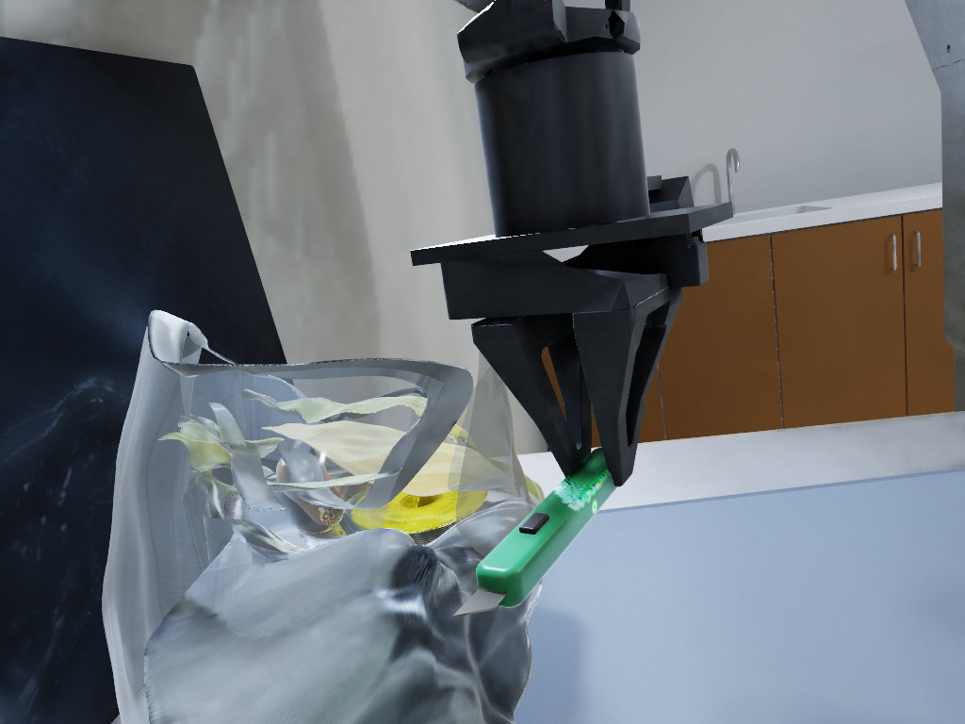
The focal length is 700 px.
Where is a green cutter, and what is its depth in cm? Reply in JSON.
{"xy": [512, 580], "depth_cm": 20.2}
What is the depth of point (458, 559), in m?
0.314
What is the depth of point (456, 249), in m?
0.249
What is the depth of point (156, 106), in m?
0.495
